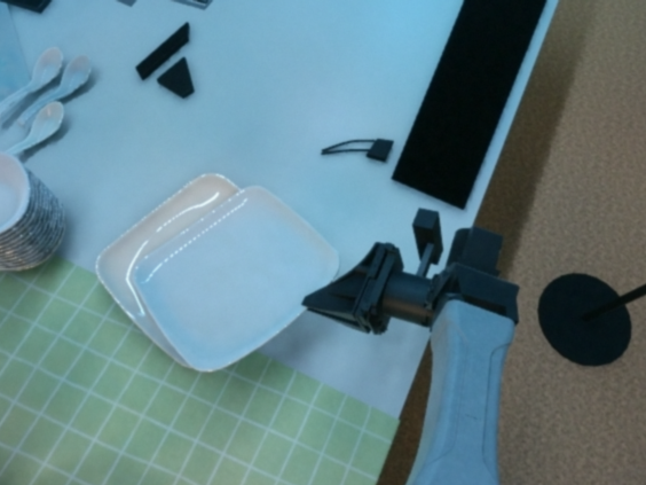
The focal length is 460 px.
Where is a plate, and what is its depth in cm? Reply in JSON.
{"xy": [183, 283], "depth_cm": 64.0}
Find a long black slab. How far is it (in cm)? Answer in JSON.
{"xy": [481, 75], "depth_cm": 86.7}
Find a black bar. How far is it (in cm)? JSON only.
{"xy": [158, 56], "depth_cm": 81.0}
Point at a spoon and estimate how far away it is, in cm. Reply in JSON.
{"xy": [46, 126], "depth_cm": 74.4}
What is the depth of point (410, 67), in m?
0.876
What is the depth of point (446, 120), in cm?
82.1
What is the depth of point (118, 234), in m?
0.700
